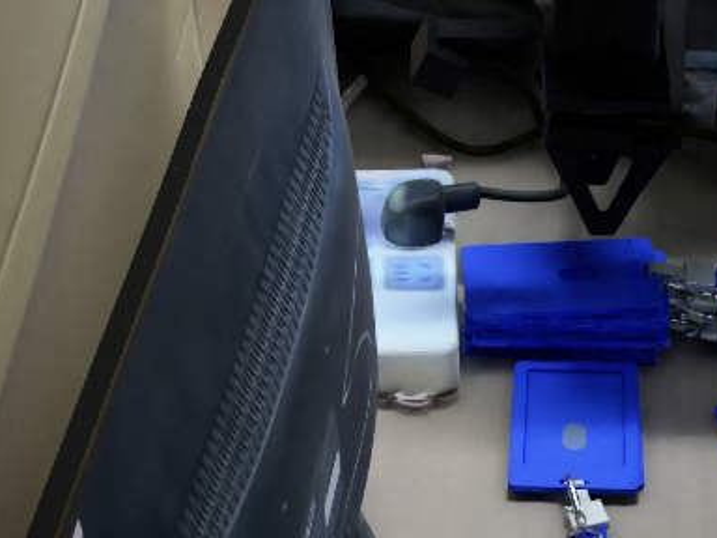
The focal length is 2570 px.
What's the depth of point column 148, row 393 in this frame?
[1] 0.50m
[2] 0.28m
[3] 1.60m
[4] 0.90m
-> 4
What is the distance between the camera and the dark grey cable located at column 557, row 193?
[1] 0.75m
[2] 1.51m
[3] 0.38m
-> 2
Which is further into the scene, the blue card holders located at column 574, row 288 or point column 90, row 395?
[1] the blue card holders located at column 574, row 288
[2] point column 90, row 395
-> 1
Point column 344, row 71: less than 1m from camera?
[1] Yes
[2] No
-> 2
